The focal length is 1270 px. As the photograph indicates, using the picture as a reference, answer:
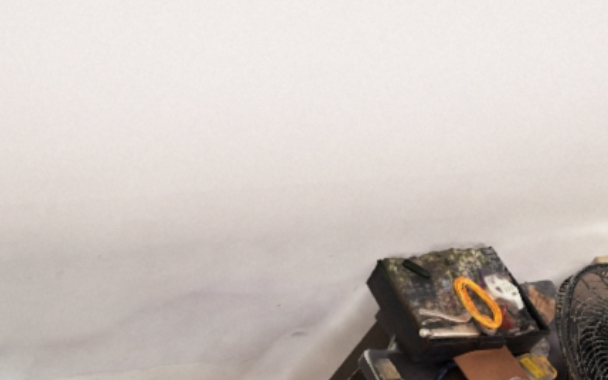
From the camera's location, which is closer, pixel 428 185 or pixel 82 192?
pixel 82 192

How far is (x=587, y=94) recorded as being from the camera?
240.1 centimetres

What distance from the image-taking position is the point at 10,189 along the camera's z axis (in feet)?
6.267

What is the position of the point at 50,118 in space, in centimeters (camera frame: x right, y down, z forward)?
(-36.2, -10.2, 182.8)

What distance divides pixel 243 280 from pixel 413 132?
1.420 ft

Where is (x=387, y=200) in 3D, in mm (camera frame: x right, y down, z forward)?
(158, 20, 2392)

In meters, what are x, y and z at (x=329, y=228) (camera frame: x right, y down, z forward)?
(0.048, 0.073, 2.381)

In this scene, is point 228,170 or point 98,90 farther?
point 228,170

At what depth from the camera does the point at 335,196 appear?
2.303m

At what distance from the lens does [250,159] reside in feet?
6.911

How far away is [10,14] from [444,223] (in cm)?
115.4

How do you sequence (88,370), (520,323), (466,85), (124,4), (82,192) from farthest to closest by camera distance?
(520,323) > (88,370) > (466,85) > (82,192) > (124,4)

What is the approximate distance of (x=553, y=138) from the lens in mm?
2475

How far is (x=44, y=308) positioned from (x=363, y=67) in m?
0.685

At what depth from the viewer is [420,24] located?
2.022 m

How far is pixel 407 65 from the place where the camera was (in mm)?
2091

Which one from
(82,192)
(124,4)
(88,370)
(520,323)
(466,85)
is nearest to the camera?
(124,4)

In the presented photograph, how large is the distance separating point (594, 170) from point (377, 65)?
0.786 meters

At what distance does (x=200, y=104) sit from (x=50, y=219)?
30.4 centimetres

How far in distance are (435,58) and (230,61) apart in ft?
1.287

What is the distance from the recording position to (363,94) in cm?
210.0

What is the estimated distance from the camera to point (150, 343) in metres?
2.424

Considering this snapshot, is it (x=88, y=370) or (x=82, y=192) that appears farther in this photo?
(x=88, y=370)
